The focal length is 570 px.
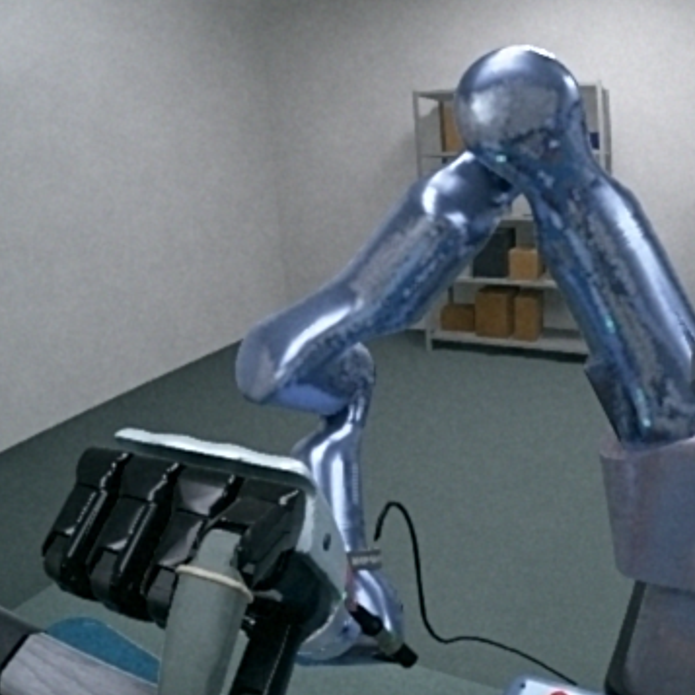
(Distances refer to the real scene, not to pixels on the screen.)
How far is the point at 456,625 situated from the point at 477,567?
0.29 metres

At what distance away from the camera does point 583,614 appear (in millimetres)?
1480

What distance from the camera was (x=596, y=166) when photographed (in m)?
0.32

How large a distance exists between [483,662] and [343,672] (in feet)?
1.27

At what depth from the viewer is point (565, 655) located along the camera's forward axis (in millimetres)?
1340

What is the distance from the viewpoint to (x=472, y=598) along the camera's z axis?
5.331 ft

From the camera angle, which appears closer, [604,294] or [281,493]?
[281,493]

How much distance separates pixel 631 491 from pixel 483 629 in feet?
4.47

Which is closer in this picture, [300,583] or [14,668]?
[14,668]

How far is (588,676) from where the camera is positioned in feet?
4.10

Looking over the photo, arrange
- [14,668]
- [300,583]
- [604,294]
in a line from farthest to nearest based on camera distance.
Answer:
[604,294] → [300,583] → [14,668]

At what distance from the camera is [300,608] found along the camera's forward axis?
18.4 centimetres

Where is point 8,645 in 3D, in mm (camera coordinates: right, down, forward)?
(-96, 82, 125)

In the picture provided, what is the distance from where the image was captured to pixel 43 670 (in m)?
0.12

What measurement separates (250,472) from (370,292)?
0.24 meters

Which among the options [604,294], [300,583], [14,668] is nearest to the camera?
[14,668]

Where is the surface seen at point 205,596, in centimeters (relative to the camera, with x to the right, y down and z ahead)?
(-3.2, 5.6, 11.7)

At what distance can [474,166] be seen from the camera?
39.9cm

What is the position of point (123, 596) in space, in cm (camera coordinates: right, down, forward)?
(-6.7, 7.3, 14.8)

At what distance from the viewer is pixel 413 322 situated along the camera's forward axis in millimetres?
419

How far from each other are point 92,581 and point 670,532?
0.36m

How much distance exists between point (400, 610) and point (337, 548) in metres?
0.23
